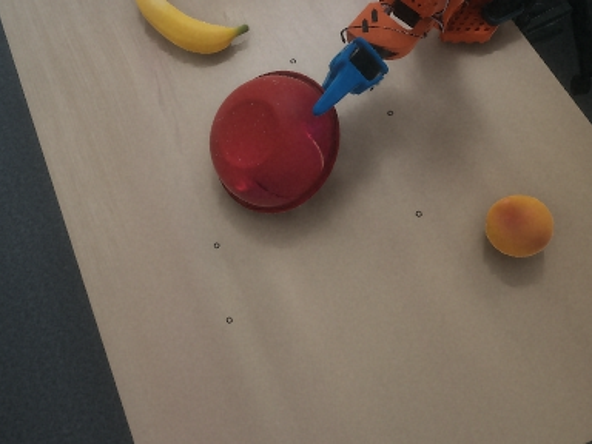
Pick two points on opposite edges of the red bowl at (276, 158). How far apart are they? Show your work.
Actual size ≈ 14.6 cm
Edges: (215, 172), (335, 112)
Apparent size = √((335 − 215)² + (172 − 112)²) = 134 px
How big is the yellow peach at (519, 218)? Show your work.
Actual size ≈ 6.2 cm
Edges: (519, 196), (519, 257)
Apparent size = 257 − 196 = 61 px
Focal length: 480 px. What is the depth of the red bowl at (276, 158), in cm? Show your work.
Distance = focal length × actual size ÷ apparent size = 480 × 14.6 ÷ 134 = 52.3 cm
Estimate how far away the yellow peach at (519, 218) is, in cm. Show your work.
Distance = focal length × actual size ÷ apparent size = 480 × 6.2 ÷ 61 = 48.8 cm
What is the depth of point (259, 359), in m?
0.524
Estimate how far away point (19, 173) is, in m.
1.492
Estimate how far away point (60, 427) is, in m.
1.259
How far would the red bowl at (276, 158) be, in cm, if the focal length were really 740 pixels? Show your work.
Distance = focal length × actual size ÷ apparent size = 740 × 14.6 ÷ 134 = 80.6 cm
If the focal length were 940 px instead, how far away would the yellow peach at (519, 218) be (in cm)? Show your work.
Distance = focal length × actual size ÷ apparent size = 940 × 6.2 ÷ 61 = 95.5 cm
